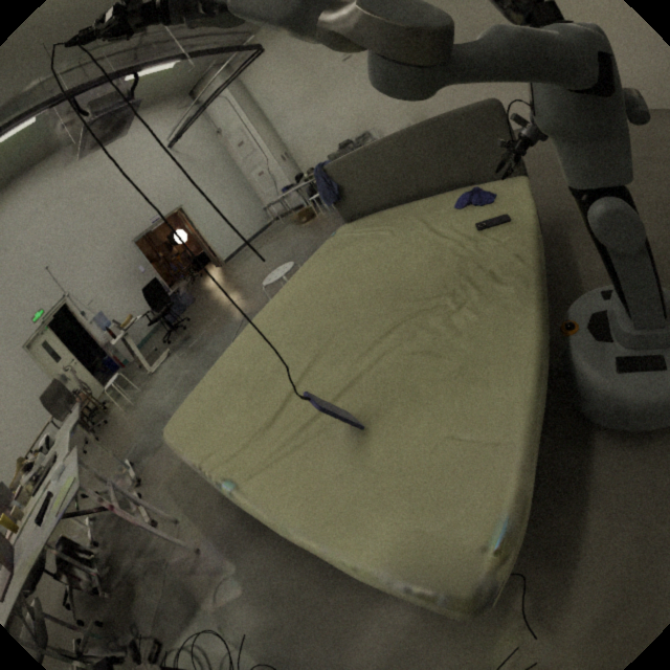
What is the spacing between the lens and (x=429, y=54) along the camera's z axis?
0.639 feet

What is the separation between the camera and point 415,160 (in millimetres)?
1702

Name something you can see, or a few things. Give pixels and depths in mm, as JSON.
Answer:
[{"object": "crumpled blue cloth", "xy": [476, 197], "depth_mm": 1363}]

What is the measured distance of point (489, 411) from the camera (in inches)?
22.84

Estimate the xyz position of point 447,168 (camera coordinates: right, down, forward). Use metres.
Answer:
(0.711, -1.055, 1.636)

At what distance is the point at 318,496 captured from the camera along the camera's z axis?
0.641 meters

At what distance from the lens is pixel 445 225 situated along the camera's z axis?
138.2cm

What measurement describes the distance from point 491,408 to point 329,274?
1234 mm

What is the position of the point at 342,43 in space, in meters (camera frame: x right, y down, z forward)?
(0.009, -0.337, 0.238)

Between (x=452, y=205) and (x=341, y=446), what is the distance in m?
1.457

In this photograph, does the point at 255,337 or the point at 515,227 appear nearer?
the point at 515,227

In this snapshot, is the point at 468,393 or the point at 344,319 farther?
the point at 344,319

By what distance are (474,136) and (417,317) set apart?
1.316m

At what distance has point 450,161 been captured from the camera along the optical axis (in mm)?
1594

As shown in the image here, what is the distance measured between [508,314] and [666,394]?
0.568 metres

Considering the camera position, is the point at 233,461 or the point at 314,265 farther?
the point at 314,265

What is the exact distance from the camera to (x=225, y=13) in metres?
0.257

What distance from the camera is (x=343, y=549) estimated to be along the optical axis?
50.7 centimetres
